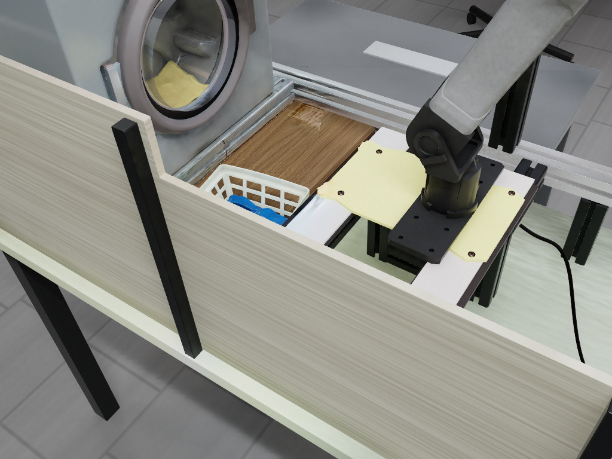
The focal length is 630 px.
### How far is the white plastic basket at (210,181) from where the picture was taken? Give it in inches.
35.9 inches

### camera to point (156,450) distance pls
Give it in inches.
63.1 inches

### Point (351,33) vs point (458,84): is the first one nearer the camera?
nope

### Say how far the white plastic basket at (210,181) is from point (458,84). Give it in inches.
16.0 inches

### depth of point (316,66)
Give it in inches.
58.1 inches

